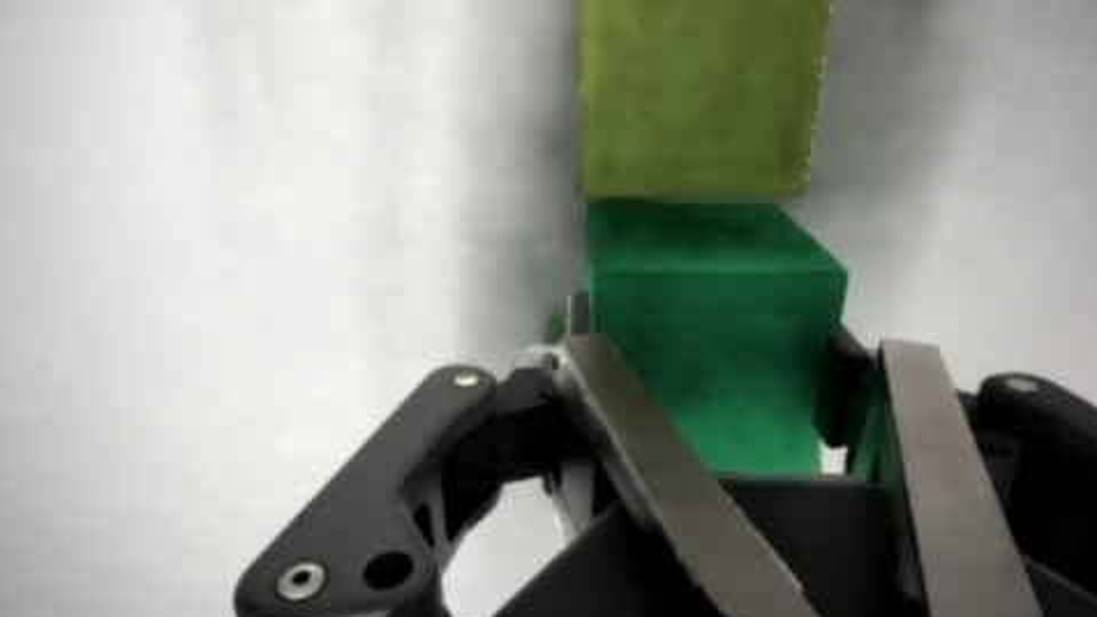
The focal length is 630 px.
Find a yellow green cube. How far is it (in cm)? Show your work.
Position in the image: (663, 91)
Opposite edges: (579, 71), (822, 71)
Apparent size = 822 - 579 = 243 px
True size: about 5.4 cm
Depth = focal length * true size / apparent size = 630 * 5.4 / 243 = 14.0 cm
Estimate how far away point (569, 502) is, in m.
0.113
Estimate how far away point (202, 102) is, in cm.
20.5
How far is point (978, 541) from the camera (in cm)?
7.1
